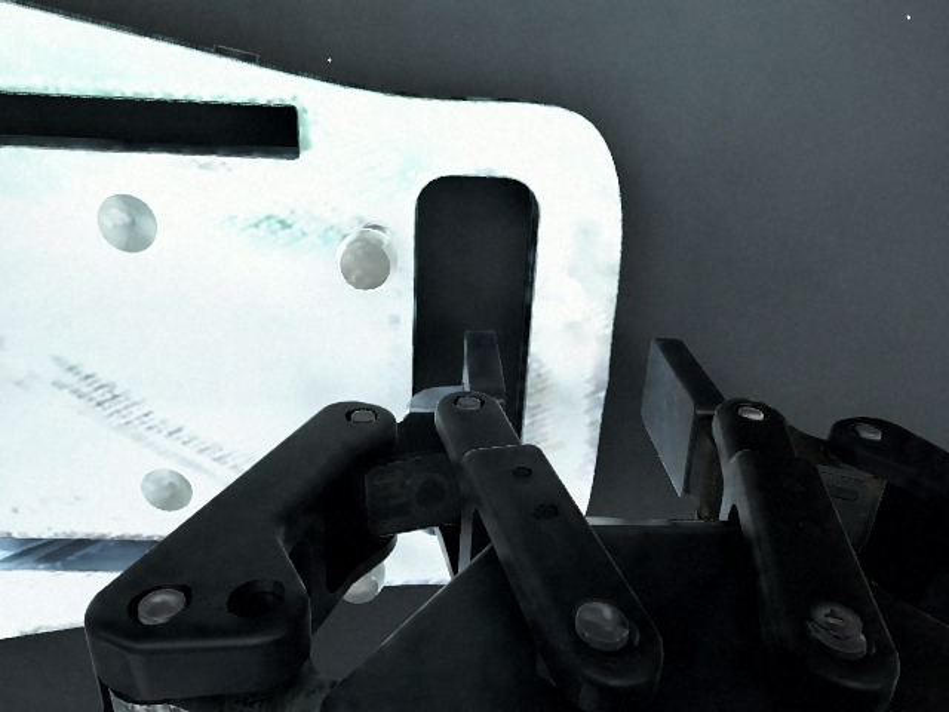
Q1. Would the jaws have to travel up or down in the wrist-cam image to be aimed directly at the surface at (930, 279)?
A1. Up from the camera's view.

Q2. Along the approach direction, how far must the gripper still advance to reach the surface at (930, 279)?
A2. 21 millimeters or so.

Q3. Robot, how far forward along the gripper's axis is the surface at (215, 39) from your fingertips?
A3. Estimated 22 millimeters.

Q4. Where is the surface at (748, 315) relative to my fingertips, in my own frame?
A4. 52 millimeters to the right, 6 millimeters up and 21 millimeters forward, gripper frame.

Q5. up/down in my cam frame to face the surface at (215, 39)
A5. Camera frame says up.

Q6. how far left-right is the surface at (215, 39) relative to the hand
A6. Just about 81 millimeters to the left.

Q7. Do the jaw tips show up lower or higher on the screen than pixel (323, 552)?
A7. The jaw tips are higher in the image.

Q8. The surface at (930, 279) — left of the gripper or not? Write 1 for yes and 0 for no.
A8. 0

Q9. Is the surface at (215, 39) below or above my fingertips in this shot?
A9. In the shot, the surface at (215, 39) is above the fingertips.

